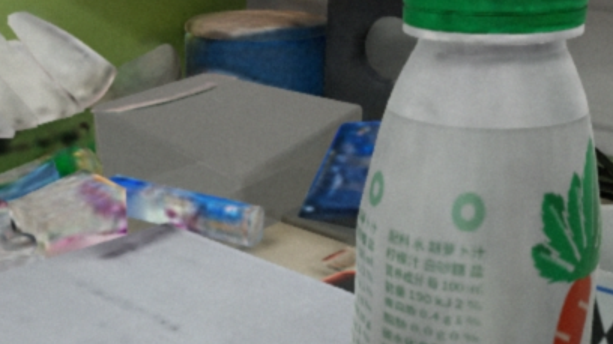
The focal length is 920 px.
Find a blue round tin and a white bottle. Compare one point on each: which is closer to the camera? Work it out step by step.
Blue round tin: at (274, 27), depth: about 71.4 cm
White bottle: at (439, 287), depth: about 20.5 cm
Depths: 20.5 < 71.4
Closer to the camera: white bottle
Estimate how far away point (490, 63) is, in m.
0.20
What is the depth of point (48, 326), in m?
0.45
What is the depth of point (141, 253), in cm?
53.6
